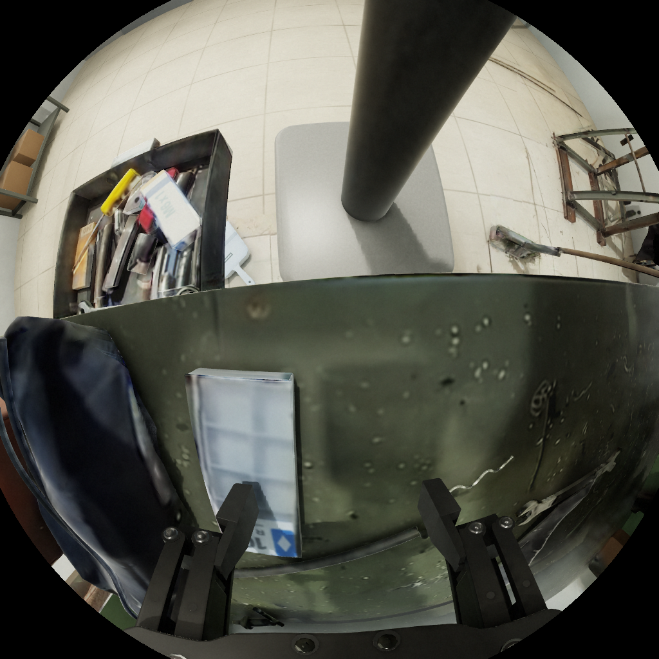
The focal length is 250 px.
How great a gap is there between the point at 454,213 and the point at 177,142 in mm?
959

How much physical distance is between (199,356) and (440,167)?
3.650 feet

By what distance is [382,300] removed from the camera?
86 mm

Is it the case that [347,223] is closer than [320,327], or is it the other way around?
[320,327]

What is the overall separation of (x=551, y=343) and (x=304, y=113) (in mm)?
1178

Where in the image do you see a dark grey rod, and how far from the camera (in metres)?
(356, 551), 0.094 metres

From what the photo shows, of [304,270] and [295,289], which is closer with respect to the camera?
[295,289]

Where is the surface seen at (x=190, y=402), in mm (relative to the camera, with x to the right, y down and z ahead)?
(-50, 26, 79)

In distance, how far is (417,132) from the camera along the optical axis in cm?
22.8

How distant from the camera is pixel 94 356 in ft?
0.223

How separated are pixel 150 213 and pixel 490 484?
373 millimetres

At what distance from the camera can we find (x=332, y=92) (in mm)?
774

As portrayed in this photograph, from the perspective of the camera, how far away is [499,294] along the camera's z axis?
0.281 ft

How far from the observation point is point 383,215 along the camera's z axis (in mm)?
590

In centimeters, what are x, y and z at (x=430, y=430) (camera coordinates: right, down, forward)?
(4.1, 4.1, 9.1)

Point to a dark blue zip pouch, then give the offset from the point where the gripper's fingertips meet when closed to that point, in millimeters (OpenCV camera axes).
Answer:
(80, 377), offset (-92, -47, -19)

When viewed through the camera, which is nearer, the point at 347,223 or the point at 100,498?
the point at 100,498

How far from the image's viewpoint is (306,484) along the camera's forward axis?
9.4 cm

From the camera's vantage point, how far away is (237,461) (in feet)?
0.266
